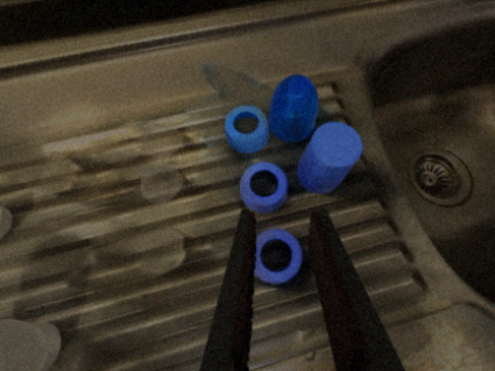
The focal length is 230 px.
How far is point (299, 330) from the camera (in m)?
0.18
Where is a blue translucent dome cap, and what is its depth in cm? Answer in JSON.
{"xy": [298, 91], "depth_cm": 18.7}
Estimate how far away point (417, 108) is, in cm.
43.1
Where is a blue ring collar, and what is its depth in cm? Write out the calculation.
Position in the image: (295, 245)
Endpoints: (276, 284), (280, 228)
Size in the image = √((280 - 276)² + (284 - 228)²) = 56 px
Real size ≈ 4.1 cm
Distance = focal length × real size / size in the image = 230 × 4.1 / 56 = 16.8 cm
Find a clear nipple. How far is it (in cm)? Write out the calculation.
Position in the image: (162, 182)
Endpoints: (159, 164), (159, 203)
Size in the image = 203 - 164 = 39 px
Real size ≈ 3.5 cm
Distance = focal length × real size / size in the image = 230 × 3.5 / 39 = 20.6 cm
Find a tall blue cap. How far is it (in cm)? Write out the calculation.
Position in the image: (326, 146)
Endpoints: (306, 146), (349, 169)
Size in the image = √((349 - 306)² + (169 - 146)²) = 49 px
Real size ≈ 3.6 cm
Distance = focal length × real size / size in the image = 230 × 3.6 / 49 = 16.9 cm
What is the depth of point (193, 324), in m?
0.18
